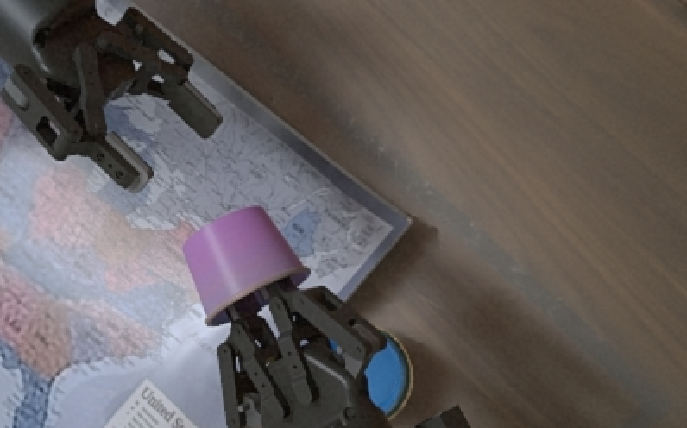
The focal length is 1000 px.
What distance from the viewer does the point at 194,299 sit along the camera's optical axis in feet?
2.922

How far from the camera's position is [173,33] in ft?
3.040

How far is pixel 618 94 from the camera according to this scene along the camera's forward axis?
877mm

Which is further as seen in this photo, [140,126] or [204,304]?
[140,126]

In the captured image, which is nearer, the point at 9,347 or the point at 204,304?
the point at 204,304

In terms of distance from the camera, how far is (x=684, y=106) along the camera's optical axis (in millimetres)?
870

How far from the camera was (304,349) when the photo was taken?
61.3 centimetres

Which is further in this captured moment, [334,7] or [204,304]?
[334,7]

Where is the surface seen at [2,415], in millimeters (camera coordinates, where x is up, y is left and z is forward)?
(-186, 315, 900)

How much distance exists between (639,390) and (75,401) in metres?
0.495

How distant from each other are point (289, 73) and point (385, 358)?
27.0cm

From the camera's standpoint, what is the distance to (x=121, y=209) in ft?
2.991

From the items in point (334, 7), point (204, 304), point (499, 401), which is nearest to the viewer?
point (204, 304)

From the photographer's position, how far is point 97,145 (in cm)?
61.6

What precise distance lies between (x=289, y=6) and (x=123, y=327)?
32.9 cm

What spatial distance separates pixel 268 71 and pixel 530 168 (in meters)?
0.249

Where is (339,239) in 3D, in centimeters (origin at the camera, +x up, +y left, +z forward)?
(-2.2, 0.4, 87.0)

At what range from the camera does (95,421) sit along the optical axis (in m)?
0.888

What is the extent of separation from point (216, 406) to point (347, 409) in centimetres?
28.3

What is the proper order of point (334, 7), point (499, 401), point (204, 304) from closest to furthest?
point (204, 304)
point (499, 401)
point (334, 7)

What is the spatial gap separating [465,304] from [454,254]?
4.4 centimetres

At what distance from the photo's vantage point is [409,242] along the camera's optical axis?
0.881 m

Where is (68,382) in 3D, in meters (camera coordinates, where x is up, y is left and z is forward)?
(-0.154, 0.252, 0.897)
